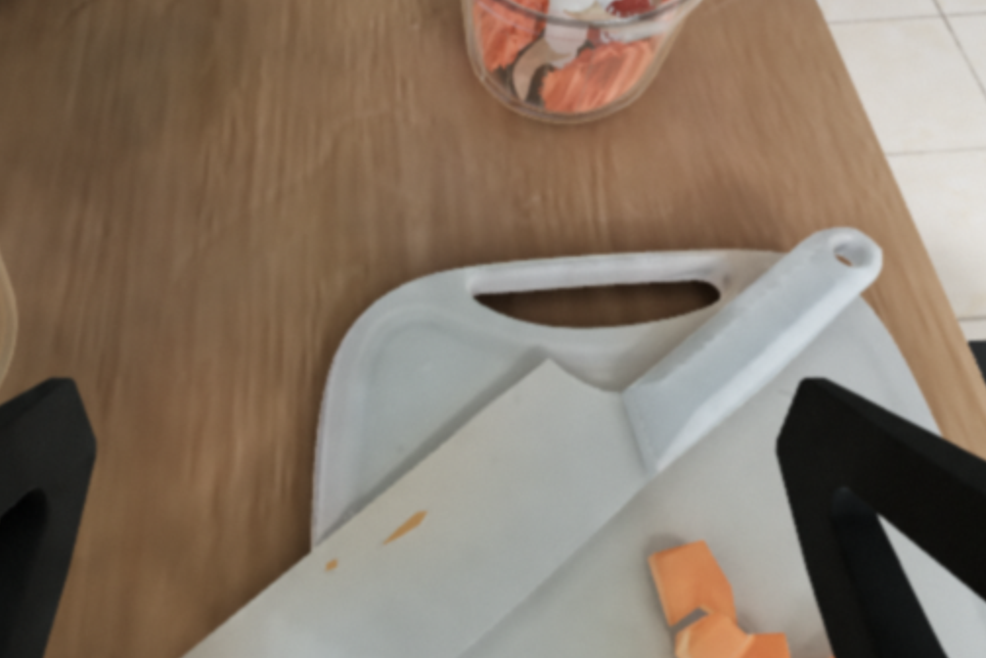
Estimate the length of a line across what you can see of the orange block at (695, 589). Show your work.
Real size ≈ 2.0 cm
Edge pixels: (661, 600), (727, 579)
Apparent size = √((727 − 661)² + (600 − 579)²) = 69 px
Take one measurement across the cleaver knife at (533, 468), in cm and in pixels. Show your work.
Real size ≈ 5.0 cm
Edge pixels: (485, 409), (588, 536)
Apparent size = √((588 − 485)² + (536 − 409)²) = 164 px
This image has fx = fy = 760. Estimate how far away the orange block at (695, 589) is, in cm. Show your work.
Distance from the camera = focal length × real size ÷ apparent size = 760 × 2.0 ÷ 69 = 22.0 cm
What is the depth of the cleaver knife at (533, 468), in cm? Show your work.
Distance from the camera = focal length × real size ÷ apparent size = 760 × 5.0 ÷ 164 = 23.2 cm
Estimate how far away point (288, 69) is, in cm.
35.1
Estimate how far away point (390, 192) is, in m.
0.317
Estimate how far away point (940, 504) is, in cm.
7.6
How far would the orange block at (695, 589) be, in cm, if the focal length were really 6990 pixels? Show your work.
Distance from the camera = focal length × real size ÷ apparent size = 6990 × 2.0 ÷ 69 = 202.6 cm
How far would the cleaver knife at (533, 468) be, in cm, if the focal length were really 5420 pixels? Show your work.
Distance from the camera = focal length × real size ÷ apparent size = 5420 × 5.0 ÷ 164 = 165.2 cm
